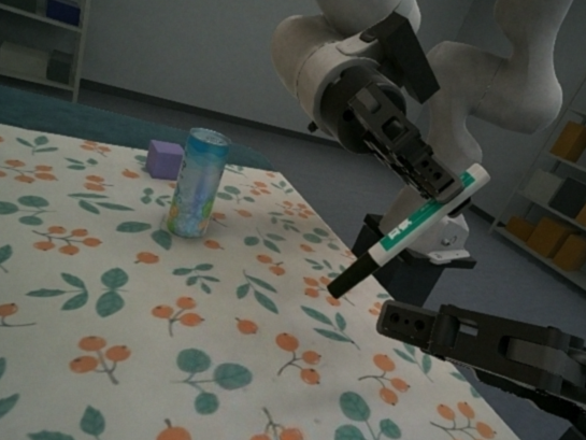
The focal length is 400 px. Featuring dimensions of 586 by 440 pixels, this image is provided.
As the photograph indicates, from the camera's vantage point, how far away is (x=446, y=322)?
7.51 inches

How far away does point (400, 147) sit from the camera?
29.1 cm

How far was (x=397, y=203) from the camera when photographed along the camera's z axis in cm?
80.8

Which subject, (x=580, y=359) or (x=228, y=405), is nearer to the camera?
(x=580, y=359)

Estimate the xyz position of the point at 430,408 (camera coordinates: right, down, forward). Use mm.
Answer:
(154, 209, 432)

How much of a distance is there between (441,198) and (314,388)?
24.1 centimetres

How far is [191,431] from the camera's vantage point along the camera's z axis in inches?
12.79

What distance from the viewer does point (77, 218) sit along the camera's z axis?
20.83 inches

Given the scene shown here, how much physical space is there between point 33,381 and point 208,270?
0.747ft

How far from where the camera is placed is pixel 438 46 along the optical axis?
701 mm

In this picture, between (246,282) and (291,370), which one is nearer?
(291,370)

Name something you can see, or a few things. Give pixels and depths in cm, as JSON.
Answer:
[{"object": "blue drink can", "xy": [204, 171], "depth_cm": 52.5}, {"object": "marker", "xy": [408, 231], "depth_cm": 28.9}]

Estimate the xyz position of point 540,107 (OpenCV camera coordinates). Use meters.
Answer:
(0.419, -0.191, 0.643)

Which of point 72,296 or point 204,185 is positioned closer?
point 72,296

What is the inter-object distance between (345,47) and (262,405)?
34.8cm

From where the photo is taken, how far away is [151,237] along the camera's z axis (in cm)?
54.7

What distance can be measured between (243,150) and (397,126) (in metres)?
0.754

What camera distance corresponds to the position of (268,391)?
0.384 m
